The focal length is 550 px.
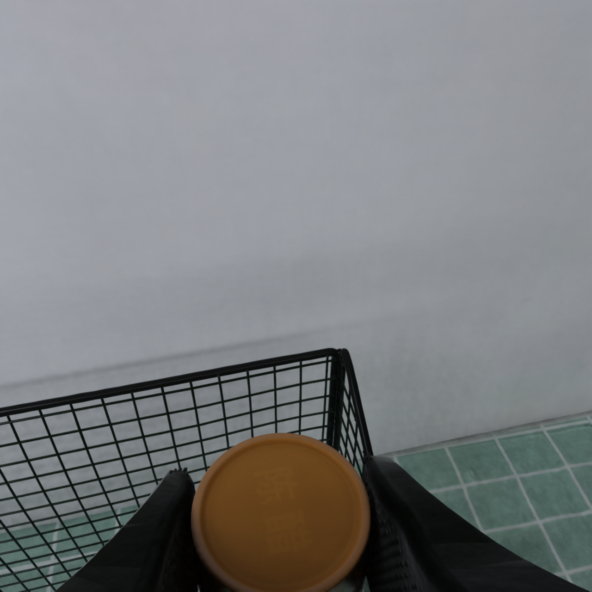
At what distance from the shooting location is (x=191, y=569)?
0.104 meters

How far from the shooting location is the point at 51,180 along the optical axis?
25.6cm

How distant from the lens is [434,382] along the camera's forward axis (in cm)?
43.0

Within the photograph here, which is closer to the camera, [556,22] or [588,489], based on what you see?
[556,22]

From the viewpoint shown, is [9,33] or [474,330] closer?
[9,33]

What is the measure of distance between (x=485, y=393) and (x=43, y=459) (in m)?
0.344

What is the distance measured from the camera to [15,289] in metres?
0.290

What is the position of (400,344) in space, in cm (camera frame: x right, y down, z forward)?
(7.4, 3.4, 39.0)

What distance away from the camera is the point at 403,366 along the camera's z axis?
408 mm

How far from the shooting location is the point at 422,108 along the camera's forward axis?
27.3 cm

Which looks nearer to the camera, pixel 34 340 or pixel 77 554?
pixel 34 340

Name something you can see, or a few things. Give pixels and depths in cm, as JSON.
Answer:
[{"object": "black wire container", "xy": [335, 399], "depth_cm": 28.0}]

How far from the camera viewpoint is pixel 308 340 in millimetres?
367

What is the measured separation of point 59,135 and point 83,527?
1.071ft

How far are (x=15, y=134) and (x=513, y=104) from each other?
23.9 centimetres

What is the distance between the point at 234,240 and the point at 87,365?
125 millimetres

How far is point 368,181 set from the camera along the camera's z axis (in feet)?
0.967

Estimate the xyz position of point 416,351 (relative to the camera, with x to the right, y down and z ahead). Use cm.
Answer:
(8.8, 4.0, 40.0)
